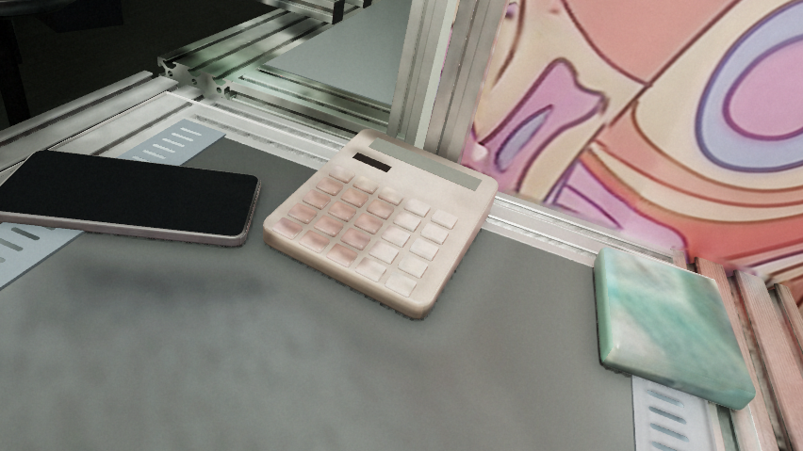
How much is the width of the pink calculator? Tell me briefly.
12.1 centimetres or so.

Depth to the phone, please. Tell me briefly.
The depth is 32.7 centimetres.

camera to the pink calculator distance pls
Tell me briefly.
The depth is 35.8 centimetres.

